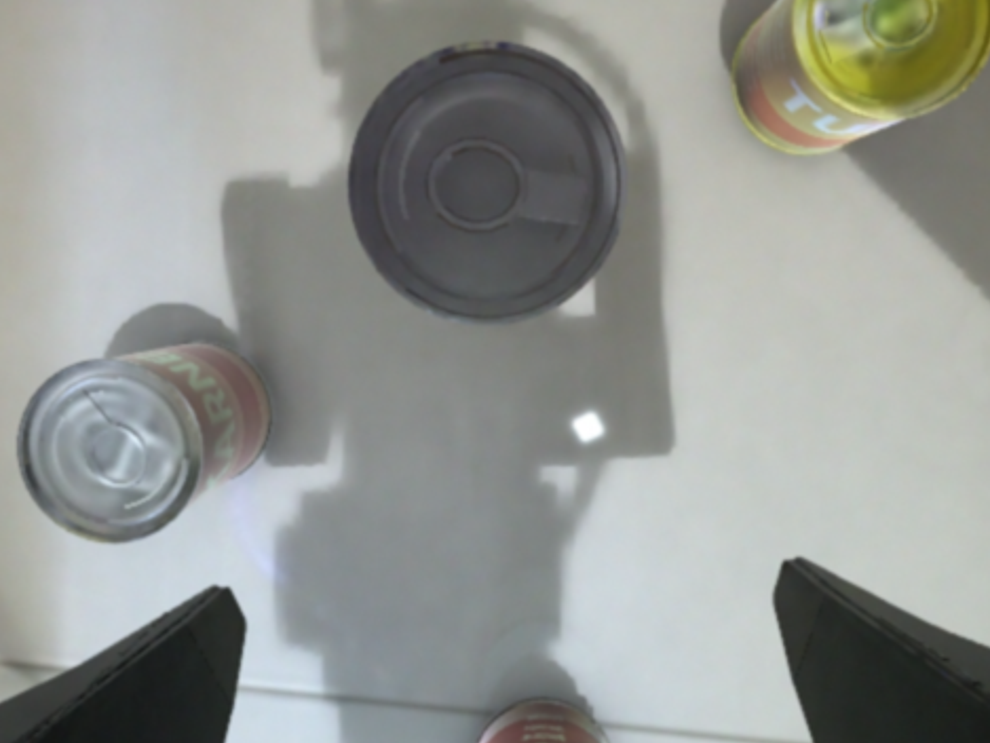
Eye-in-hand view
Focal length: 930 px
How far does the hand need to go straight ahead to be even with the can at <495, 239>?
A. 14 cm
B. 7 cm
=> B
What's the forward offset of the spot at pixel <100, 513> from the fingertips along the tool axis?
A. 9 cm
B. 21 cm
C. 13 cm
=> A
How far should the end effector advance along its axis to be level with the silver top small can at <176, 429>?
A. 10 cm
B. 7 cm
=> A
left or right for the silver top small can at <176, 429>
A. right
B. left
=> B
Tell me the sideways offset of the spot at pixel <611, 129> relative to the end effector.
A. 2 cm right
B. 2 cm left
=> A
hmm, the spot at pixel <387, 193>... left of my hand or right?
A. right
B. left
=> B
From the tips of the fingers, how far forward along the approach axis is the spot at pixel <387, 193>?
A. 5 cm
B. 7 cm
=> B
